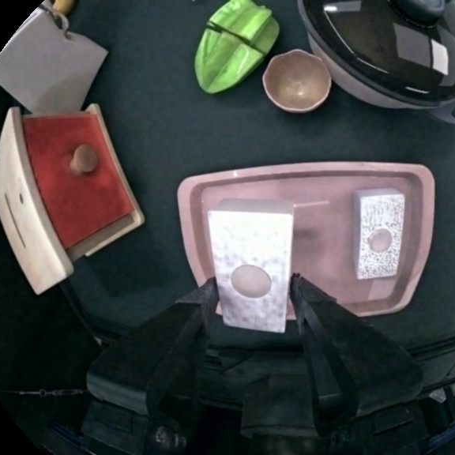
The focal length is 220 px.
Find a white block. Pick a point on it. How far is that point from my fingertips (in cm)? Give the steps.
Where the fingertips would meet: pixel (254, 281), depth: about 11.4 cm
White block: pixel (253, 247), depth: about 9.3 cm
Forward = object depth - fingertip depth = 9.3 - 11.4 = -2.1 cm
Right of the fingertips: about 0.0 cm
Down from the fingertips: about -2.0 cm
Distance = sqrt(forward^2 + right^2 + down^2) = sqrt((-2.1)^2 + 0.0^2 + (-2.0)^2) = 2.9 cm
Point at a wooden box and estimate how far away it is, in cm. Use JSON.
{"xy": [55, 193], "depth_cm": 10.9}
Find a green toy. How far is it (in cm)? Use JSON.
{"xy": [227, 48], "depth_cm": 10.3}
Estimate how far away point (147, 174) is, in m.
0.186
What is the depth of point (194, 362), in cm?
7.5
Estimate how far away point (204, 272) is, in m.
0.204
